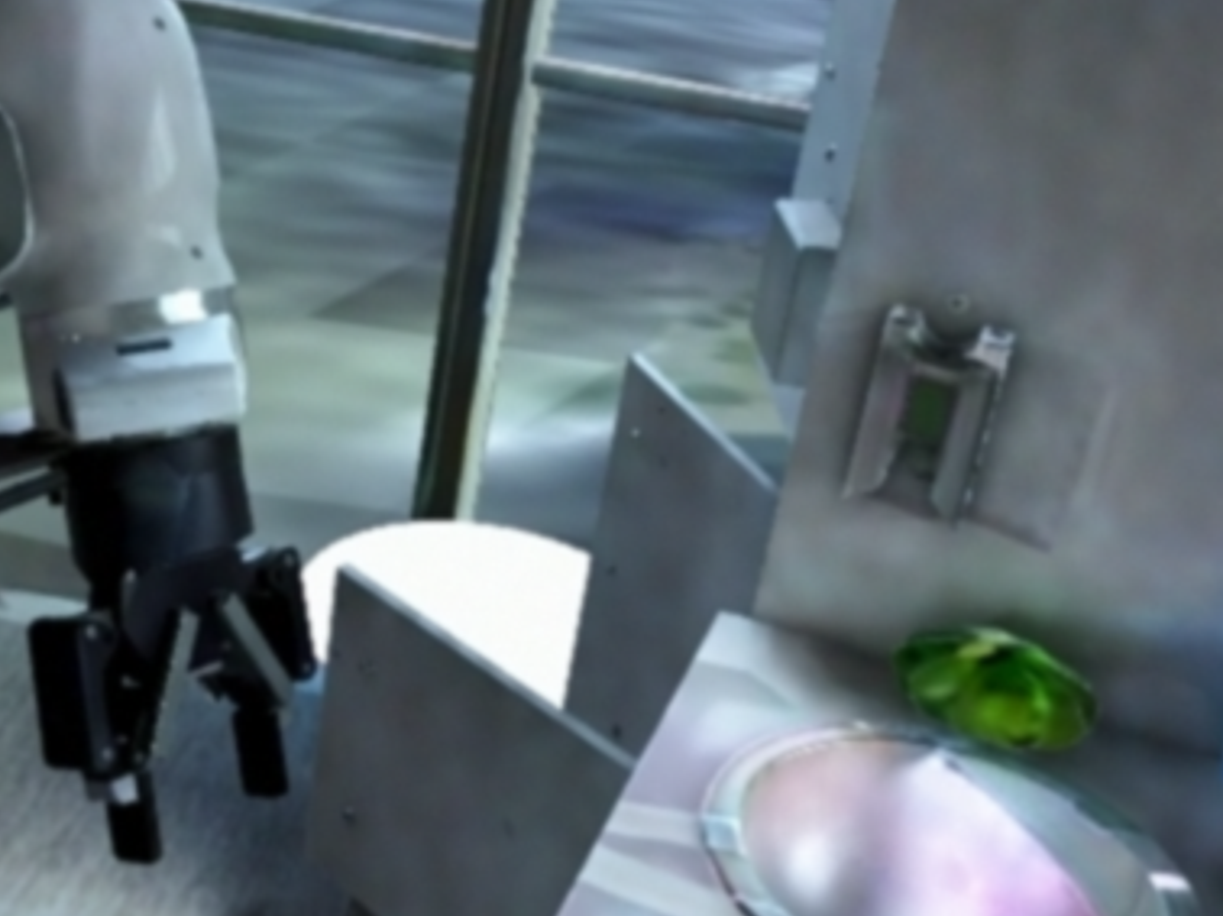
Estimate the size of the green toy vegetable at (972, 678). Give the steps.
Physical size ≈ 7.5 cm
Opposite edges: (899, 646), (1090, 731)
Size in pixels = √((1090 - 899)² + (731 - 646)²) = 209 px
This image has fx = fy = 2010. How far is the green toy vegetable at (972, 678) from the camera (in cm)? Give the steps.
Depth = focal length · physical size / size in pixels = 2010 · 7.5 / 209 = 72.1 cm
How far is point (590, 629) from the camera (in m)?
1.356
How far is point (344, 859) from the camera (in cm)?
106.6
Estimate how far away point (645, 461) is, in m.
1.269
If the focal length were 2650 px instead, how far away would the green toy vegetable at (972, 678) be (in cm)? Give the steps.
Depth = focal length · physical size / size in pixels = 2650 · 7.5 / 209 = 95.1 cm
